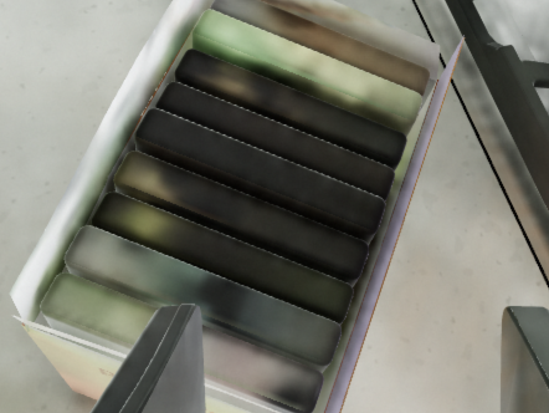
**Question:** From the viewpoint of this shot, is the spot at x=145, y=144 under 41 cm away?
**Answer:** Yes

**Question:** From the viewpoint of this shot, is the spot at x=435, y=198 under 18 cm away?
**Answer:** No

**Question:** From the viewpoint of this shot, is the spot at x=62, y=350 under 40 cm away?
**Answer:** Yes

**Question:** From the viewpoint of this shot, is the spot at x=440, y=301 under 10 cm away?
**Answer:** No

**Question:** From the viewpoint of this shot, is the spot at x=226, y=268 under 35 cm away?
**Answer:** Yes

